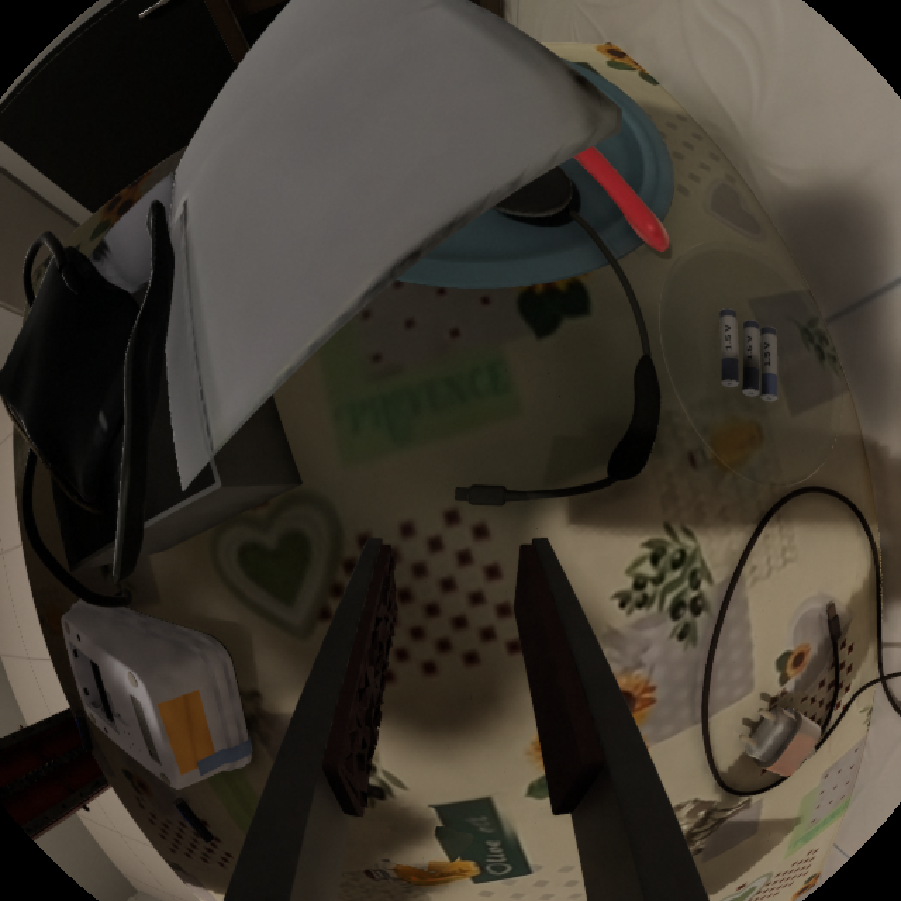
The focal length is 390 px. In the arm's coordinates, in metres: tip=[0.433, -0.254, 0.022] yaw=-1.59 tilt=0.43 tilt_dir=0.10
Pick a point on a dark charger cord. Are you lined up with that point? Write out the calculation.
Dark charger cord: at (736, 572)
Where the gripper would land: (464, 536)
Offset right in the picture ≈ 0.145 m
Offset up in the picture ≈ -0.027 m
Picture right, in the arm's axes = (cos(yaw), sin(yaw)) = (cos(-1.59), sin(-1.59)) = (-0.019, -1.000)
Picture up, in the arm's axes = (-sin(yaw), cos(yaw)) = (1.000, -0.019)
Move = offset right * picture right + offset up * picture up = 0.145 * (-0.019, -1.000) + (-0.027) * (1.000, -0.019) = (-0.030, -0.144) m
Target = tip + move = (0.433, -0.254) + (-0.030, -0.144) = (0.403, -0.398) m
Length of the move = sqrt((-0.030)^2 + (-0.144)^2) = 0.147 m
Lined up (within 0.02 m)? 0.147 >= 0.02, so no
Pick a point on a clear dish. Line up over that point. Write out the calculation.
Clear dish: at (755, 437)
Where the gripper would land: (464, 536)
Offset right in the picture ≈ 0.155 m
Offset up in the picture ≈ 0.044 m
Picture right, in the arm's axes = (cos(yaw), sin(yaw)) = (cos(-1.59), sin(-1.59)) = (-0.019, -1.000)
Picture up, in the arm's axes = (-sin(yaw), cos(yaw)) = (1.000, -0.019)
Move = offset right * picture right + offset up * picture up = 0.155 * (-0.019, -1.000) + 0.044 * (1.000, -0.019) = (0.041, -0.156) m
Target = tip + move = (0.433, -0.254) + (0.041, -0.156) = (0.474, -0.410) m
Length of the move = sqrt(0.041^2 + (-0.156)^2) = 0.161 m
Lined up before moving (within 0.02 m)? 0.161 >= 0.02, so no
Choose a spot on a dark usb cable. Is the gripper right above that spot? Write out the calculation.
Dark usb cable: at (641, 441)
Where the gripper would land: (464, 536)
Offset right in the picture ≈ 0.076 m
Offset up in the picture ≈ 0.040 m
Picture right, in the arm's axes = (cos(yaw), sin(yaw)) = (cos(-1.59), sin(-1.59)) = (-0.019, -1.000)
Picture up, in the arm's axes = (-sin(yaw), cos(yaw)) = (1.000, -0.019)
Move = offset right * picture right + offset up * picture up = 0.076 * (-0.019, -1.000) + 0.040 * (1.000, -0.019) = (0.039, -0.077) m
Target = tip + move = (0.433, -0.254) + (0.039, -0.077) = (0.472, -0.331) m
Length of the move = sqrt(0.039^2 + (-0.077)^2) = 0.086 m
Lined up (within 0.02 m)? 0.086 >= 0.02, so no
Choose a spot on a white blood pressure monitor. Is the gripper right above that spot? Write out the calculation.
White blood pressure monitor: at (192, 708)
Where the gripper would land: (464, 536)
Offset right in the picture ≈ -0.136 m
Offset up in the picture ≈ -0.097 m
Picture right, in the arm's axes = (cos(yaw), sin(yaw)) = (cos(-1.59), sin(-1.59)) = (-0.019, -1.000)
Picture up, in the arm's axes = (-sin(yaw), cos(yaw)) = (1.000, -0.019)
Move = offset right * picture right + offset up * picture up = -0.136 * (-0.019, -1.000) + (-0.097) * (1.000, -0.019) = (-0.094, 0.138) m
Target = tip + move = (0.433, -0.254) + (-0.094, 0.138) = (0.339, -0.116) m
Length of the move = sqrt((-0.094)^2 + 0.138^2) = 0.167 m
Lined up (within 0.02 m)? 0.167 >= 0.02, so no
